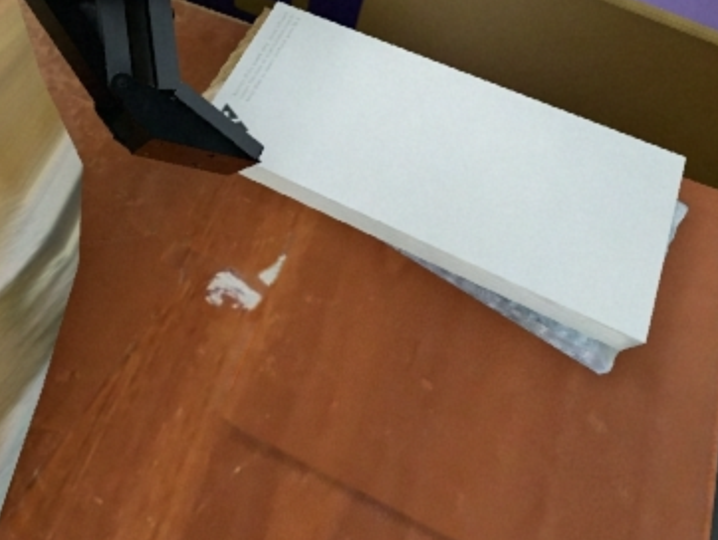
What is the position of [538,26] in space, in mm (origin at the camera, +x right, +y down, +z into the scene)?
(78, -112, 267)

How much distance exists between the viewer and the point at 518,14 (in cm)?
26.4

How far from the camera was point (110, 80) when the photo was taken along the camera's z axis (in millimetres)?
161

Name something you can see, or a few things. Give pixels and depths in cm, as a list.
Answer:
- white box (326,141): 23.0 cm

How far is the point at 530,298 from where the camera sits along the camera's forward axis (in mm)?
233

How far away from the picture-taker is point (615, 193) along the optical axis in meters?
0.248

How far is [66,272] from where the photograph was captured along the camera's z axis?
8.12 inches

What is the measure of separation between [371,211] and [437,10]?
4.74 inches

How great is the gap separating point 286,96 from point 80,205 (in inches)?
4.05

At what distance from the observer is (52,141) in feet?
0.604

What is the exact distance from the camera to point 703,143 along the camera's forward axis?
30.0 cm

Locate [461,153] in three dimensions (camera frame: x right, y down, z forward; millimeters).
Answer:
(39, -49, 240)

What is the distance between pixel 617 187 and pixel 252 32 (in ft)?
0.560

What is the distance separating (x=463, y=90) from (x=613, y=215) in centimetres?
7.5

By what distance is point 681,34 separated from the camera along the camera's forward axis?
9.84 inches
